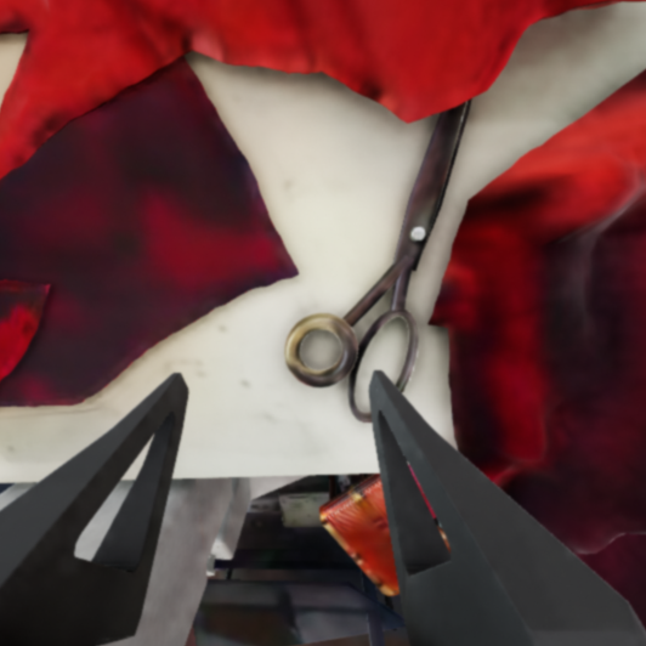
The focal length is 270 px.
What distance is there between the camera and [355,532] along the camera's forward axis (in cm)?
73.8

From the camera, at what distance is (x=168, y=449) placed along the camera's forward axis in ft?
0.316

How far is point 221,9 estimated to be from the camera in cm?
14.1

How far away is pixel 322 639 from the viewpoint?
0.942 meters

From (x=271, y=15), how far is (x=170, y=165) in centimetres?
9.9

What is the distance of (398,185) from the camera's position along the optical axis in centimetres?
18.5

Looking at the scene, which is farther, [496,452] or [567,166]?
[496,452]

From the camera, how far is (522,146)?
0.600 feet

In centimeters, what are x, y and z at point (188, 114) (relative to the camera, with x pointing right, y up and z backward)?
(-8.9, 13.4, -16.8)

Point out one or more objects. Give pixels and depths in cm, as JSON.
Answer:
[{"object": "dark scissors", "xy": [446, 140], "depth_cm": 17.2}, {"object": "dark maroon cut fabric", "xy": [148, 231], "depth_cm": 18.2}]

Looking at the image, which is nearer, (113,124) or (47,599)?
(47,599)

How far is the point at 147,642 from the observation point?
0.194m

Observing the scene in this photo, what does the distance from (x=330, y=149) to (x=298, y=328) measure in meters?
0.118

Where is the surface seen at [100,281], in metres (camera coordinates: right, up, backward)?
(-0.169, 0.031, -0.187)

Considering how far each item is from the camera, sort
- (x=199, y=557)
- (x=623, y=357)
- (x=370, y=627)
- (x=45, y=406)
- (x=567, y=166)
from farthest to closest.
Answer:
(x=370, y=627) → (x=199, y=557) → (x=45, y=406) → (x=623, y=357) → (x=567, y=166)

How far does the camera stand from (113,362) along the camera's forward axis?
0.200m

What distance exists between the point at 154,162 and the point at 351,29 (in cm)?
13.7

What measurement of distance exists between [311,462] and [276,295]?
0.140 metres
